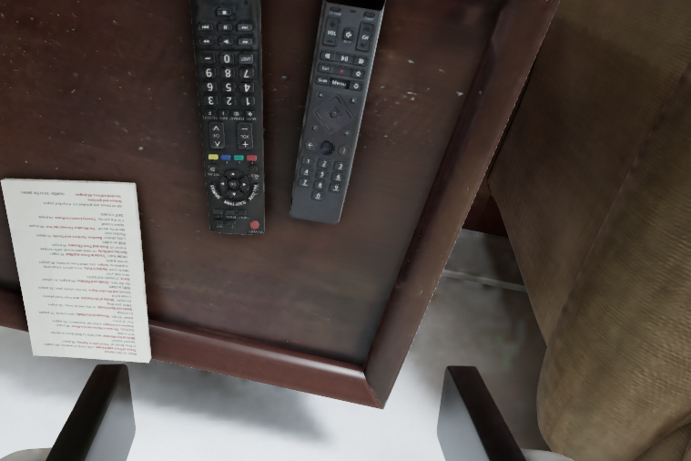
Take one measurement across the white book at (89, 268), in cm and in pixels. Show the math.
True size: about 12.7 cm
Endpoints: (19, 275), (143, 264)
Size in the image = sqrt((143 - 19)^2 + (275 - 264)^2) = 124 px
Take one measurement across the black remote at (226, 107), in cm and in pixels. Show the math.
True size: about 5.1 cm
Endpoints: (199, 108), (263, 106)
Size in the image = sqrt((263 - 199)^2 + (108 - 106)^2) = 64 px
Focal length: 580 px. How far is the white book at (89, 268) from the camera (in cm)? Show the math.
Depth = focal length * true size / size in the image = 580 * 12.7 / 124 = 59.4 cm
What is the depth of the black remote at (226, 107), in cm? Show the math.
Depth = focal length * true size / size in the image = 580 * 5.1 / 64 = 46.2 cm
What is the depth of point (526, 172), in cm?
94.7
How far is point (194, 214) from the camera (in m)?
0.538
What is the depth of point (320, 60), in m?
0.436
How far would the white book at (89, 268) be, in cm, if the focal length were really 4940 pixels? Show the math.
Depth = focal length * true size / size in the image = 4940 * 12.7 / 124 = 506.0 cm
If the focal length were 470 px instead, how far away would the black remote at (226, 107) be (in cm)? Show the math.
Depth = focal length * true size / size in the image = 470 * 5.1 / 64 = 37.5 cm
